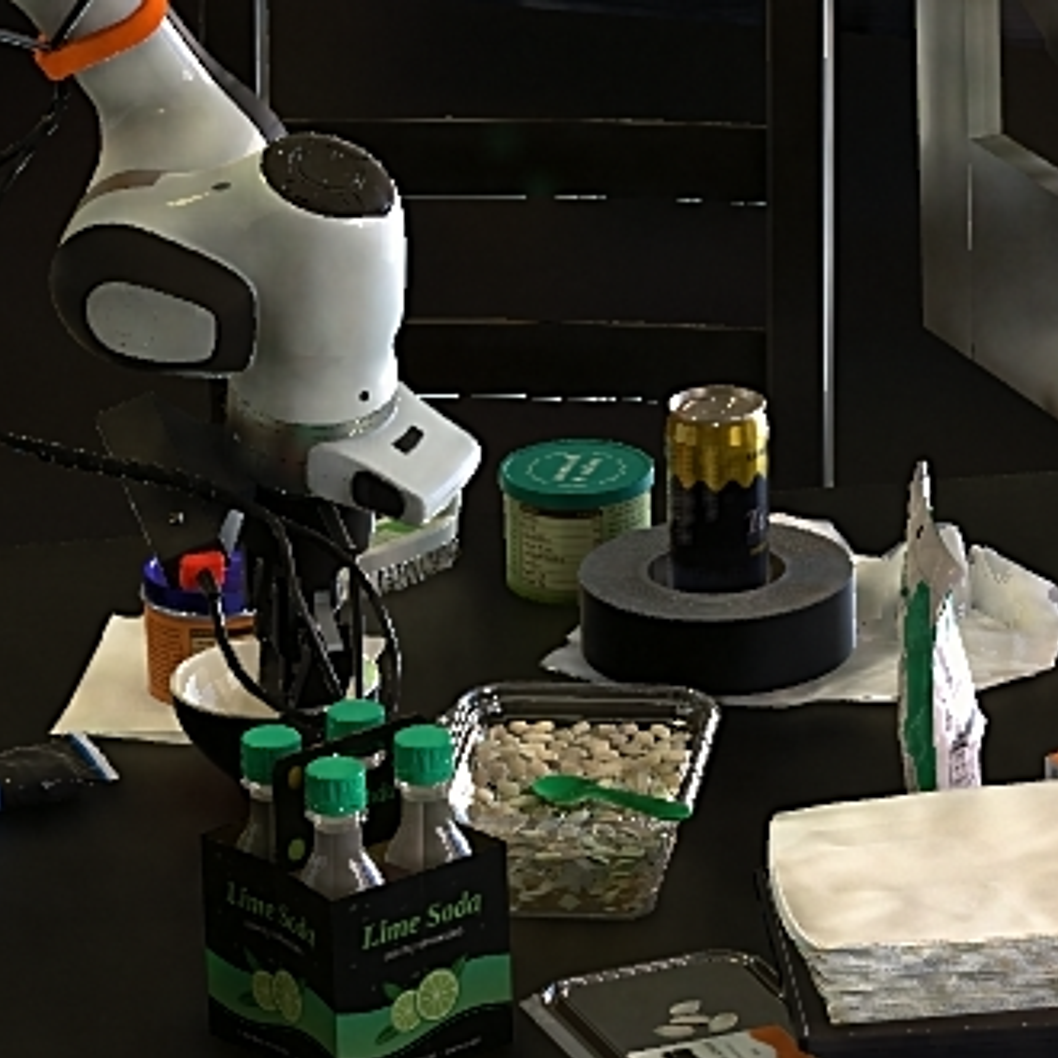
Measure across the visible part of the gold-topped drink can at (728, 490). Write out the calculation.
Physical span ≈ 5.7 cm
Edges: (666, 490), (768, 490)
Apparent span = 768 - 666 = 102 px
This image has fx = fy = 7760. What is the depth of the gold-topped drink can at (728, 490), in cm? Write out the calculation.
Distance = focal length * physical span / apparent span = 7760 * 5.7 / 102 = 433.6 cm
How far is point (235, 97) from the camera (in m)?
4.05
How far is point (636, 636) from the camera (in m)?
4.33
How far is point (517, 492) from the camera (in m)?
4.46
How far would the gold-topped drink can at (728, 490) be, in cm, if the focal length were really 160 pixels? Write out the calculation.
Distance = focal length * physical span / apparent span = 160 * 5.7 / 102 = 8.9 cm
